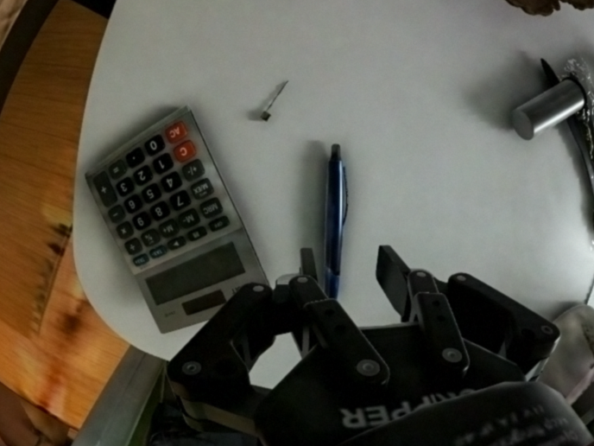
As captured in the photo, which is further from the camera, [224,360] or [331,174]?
[331,174]

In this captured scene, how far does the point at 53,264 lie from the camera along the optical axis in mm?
1009

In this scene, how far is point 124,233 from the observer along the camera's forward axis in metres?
0.19

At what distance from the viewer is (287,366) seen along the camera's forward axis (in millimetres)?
252

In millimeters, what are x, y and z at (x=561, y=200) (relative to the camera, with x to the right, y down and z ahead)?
(263, -25, 209)

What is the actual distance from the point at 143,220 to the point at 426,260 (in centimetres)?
21.9

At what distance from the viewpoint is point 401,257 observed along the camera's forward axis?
22.1 centimetres

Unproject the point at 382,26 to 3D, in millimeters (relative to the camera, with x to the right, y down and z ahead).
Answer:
(61, -138, 169)

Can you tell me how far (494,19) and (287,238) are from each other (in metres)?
0.25

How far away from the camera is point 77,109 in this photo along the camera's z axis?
0.83 meters

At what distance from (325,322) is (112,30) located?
0.801 ft

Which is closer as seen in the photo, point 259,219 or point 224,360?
point 224,360

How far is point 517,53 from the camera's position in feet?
0.56

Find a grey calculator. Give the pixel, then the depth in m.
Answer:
(180, 255), 0.199 m

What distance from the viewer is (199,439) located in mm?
452

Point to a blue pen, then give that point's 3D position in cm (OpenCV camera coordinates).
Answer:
(331,281), at (2.5, 4.3, 21.3)

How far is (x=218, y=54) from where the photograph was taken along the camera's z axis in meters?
0.17

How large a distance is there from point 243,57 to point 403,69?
11.0 centimetres
